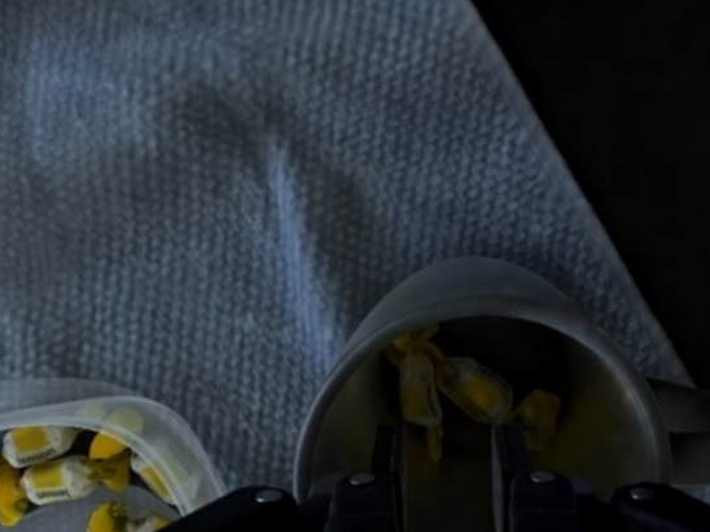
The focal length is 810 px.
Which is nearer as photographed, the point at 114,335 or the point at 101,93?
the point at 101,93

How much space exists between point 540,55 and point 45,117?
0.563 feet

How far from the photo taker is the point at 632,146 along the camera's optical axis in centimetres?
27.5

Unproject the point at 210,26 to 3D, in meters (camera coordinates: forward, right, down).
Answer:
(0.280, -0.048, -0.082)

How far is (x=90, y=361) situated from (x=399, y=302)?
0.150 metres

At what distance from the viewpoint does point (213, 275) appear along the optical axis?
29.6cm

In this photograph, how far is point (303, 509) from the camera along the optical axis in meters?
0.158

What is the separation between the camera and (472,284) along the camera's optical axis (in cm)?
19.6

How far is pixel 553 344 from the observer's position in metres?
0.278

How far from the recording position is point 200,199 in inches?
11.41

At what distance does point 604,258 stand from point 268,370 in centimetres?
12.8

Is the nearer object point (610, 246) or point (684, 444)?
point (684, 444)

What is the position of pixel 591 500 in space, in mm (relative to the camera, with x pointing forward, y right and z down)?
(156, 47, 46)

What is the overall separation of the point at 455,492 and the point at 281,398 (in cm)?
7.4

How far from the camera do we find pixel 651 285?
28.1 centimetres

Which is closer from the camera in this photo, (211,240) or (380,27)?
(380,27)

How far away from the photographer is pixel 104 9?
0.935ft
